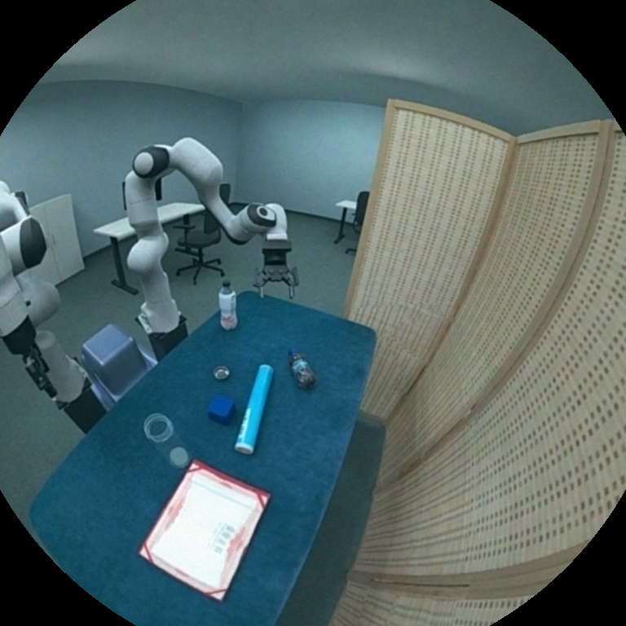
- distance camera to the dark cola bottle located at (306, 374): 76.3 centimetres
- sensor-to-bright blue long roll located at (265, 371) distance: 76.7 centimetres
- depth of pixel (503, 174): 62.0 centimetres
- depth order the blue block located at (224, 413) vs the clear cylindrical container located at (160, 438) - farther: the blue block
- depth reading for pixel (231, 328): 97.1 centimetres
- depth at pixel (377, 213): 91.8 centimetres
